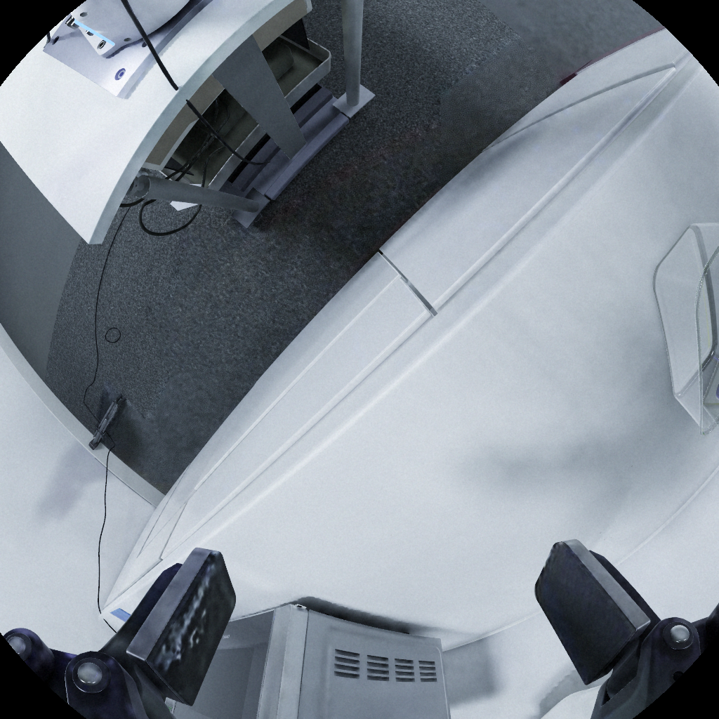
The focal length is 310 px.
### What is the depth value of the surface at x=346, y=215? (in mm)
948

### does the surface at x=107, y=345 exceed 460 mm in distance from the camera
yep

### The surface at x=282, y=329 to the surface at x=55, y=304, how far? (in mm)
1302

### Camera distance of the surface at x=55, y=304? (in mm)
1038

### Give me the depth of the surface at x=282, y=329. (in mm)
1108

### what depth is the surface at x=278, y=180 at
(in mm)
830

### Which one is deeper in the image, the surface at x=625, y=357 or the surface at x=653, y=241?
surface at x=625, y=357

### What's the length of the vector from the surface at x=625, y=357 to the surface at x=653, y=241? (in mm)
90

